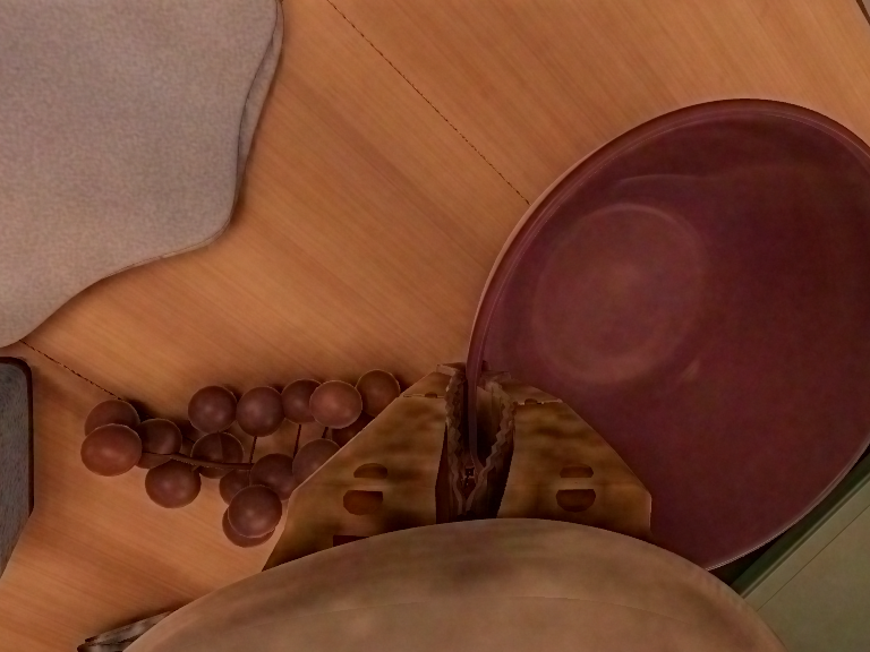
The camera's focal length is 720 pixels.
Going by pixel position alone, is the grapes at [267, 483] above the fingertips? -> No.
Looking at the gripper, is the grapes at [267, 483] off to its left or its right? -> Left.
